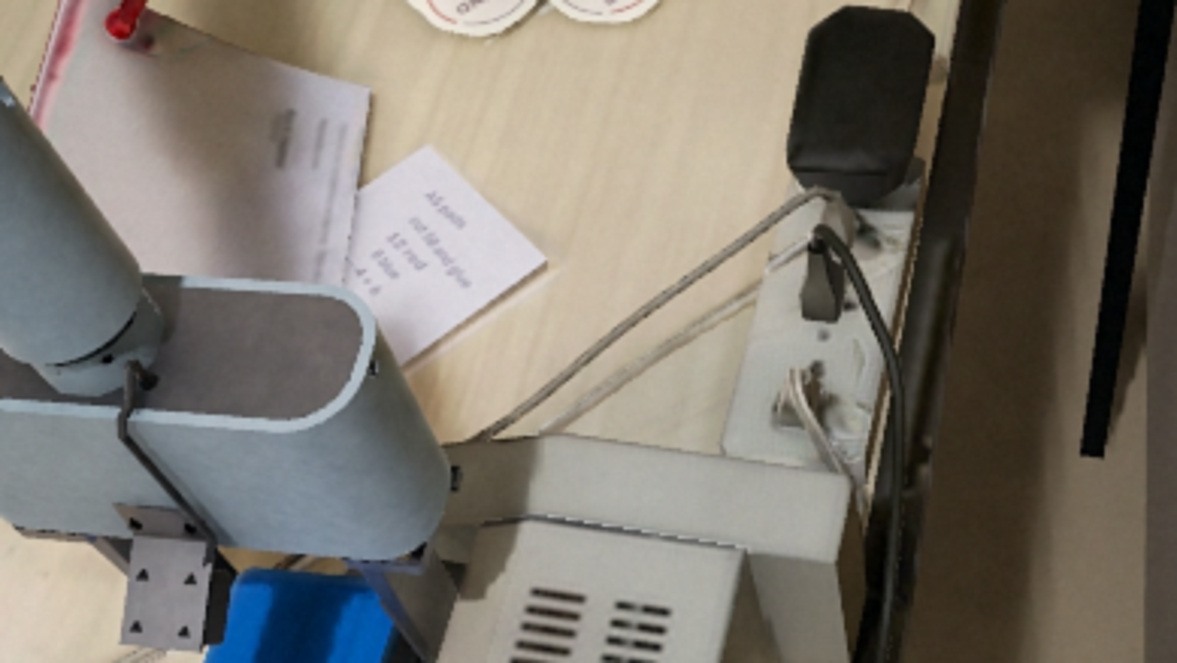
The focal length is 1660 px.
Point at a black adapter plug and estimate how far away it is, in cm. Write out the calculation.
Position in the image: (836, 149)
Opposite edges: (796, 90), (922, 113)
Size in pixels = √((922 − 796)² + (113 − 90)²) = 128 px
Physical size ≈ 5.8 cm
Depth = focal length × physical size / size in pixels = 1660 × 5.8 / 128 = 75.2 cm
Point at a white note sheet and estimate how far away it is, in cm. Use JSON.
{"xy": [413, 289], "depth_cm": 78.5}
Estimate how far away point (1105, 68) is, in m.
1.755
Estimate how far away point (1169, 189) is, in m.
1.432
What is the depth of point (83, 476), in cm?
49.1
